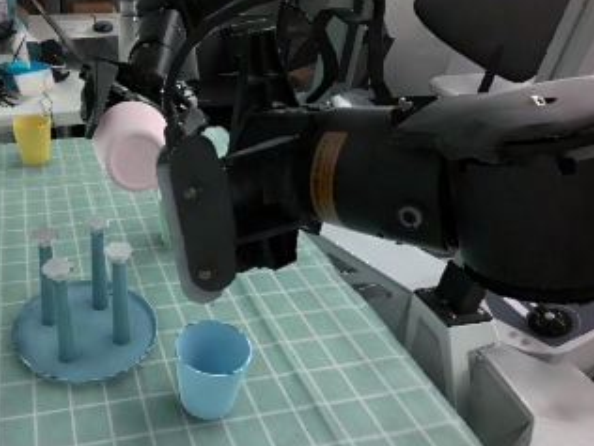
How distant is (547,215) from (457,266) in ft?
1.793

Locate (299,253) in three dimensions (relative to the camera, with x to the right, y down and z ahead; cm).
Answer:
(-0.9, 4.8, 81.7)

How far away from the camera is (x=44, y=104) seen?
4.033 ft

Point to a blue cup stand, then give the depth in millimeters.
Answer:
[125, 330], 554 millimeters

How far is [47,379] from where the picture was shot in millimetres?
496

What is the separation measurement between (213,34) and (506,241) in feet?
0.613

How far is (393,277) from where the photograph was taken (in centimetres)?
90.9

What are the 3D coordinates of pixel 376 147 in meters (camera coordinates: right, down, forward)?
(0.027, -0.030, 0.234)

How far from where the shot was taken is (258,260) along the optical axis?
34.5 cm

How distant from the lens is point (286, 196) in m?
0.266

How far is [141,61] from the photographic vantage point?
1.659 feet

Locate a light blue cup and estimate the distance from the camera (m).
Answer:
(222, 349), 0.533 m

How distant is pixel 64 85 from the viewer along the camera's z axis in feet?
4.520

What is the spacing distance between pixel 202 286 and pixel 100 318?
15.72 inches

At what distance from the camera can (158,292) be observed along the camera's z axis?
66.5 centimetres

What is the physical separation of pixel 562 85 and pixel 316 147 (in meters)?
0.089
